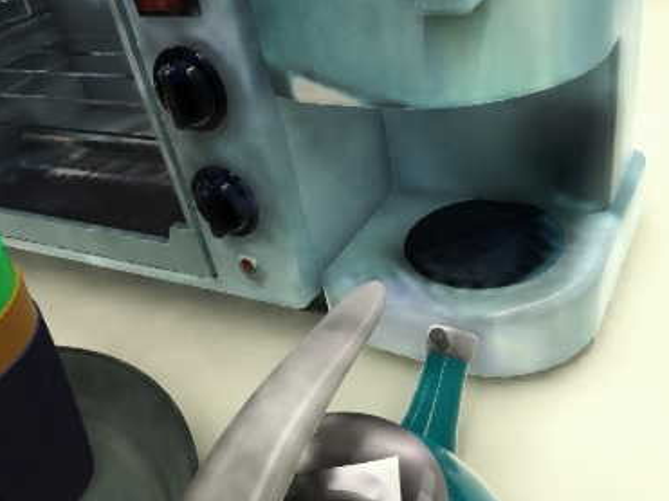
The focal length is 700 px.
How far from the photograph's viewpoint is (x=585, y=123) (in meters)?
0.33

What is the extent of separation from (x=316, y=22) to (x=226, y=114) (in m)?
0.06

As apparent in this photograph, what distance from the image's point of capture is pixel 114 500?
30.2 centimetres

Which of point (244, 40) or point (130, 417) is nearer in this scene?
point (244, 40)

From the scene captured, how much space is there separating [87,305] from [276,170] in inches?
7.72

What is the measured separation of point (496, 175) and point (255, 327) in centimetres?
15.5

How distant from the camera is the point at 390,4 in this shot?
0.24 meters

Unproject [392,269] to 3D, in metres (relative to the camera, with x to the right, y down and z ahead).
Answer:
(0.028, 0.009, 0.341)

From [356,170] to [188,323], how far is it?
132 millimetres

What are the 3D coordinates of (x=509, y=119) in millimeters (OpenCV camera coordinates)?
(86, -64, 344)

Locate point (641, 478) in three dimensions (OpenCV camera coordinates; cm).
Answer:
(12.0, 9.0, 26.8)

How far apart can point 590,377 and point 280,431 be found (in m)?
0.21

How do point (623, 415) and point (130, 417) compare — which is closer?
point (623, 415)

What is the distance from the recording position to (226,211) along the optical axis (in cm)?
32.3

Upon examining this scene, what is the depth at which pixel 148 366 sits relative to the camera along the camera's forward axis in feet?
1.25

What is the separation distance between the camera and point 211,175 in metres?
0.32

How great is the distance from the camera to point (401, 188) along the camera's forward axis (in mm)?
402

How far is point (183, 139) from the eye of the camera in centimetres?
32.3

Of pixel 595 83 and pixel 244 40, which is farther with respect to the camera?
pixel 595 83

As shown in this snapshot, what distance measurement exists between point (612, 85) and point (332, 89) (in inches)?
5.30

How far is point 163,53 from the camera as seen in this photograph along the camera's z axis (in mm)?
294
